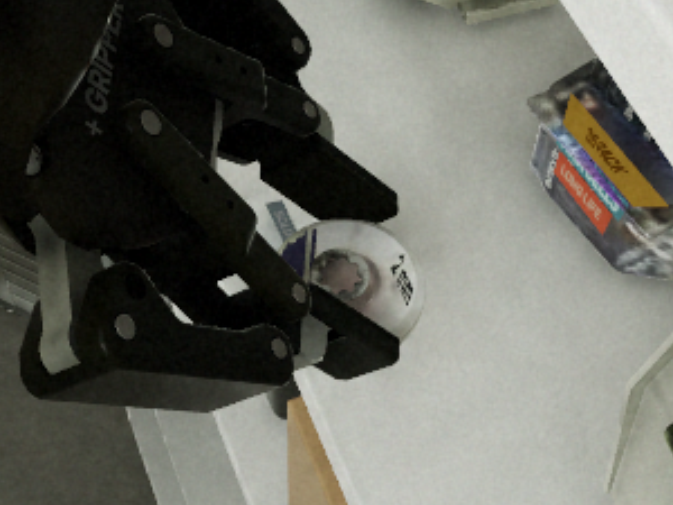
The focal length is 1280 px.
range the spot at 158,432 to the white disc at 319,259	1175 mm
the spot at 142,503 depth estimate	1501 mm
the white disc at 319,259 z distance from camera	356 mm
